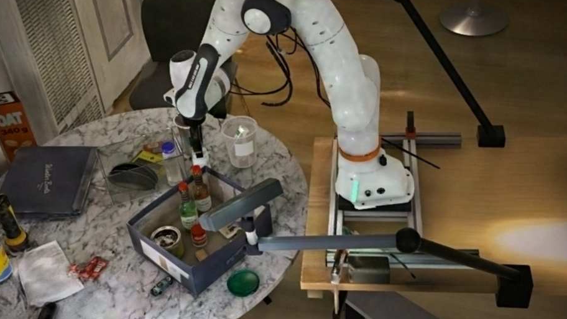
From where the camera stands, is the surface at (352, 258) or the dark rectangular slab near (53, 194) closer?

surface at (352, 258)

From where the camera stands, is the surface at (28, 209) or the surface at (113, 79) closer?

surface at (28, 209)

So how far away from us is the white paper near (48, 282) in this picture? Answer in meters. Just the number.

2.05

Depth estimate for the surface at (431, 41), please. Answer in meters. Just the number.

2.21

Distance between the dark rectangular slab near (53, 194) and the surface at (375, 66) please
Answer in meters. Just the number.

1.10

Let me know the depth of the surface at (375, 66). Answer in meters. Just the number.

1.92

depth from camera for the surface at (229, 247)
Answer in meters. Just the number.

1.98

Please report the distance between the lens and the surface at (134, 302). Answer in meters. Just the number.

1.98

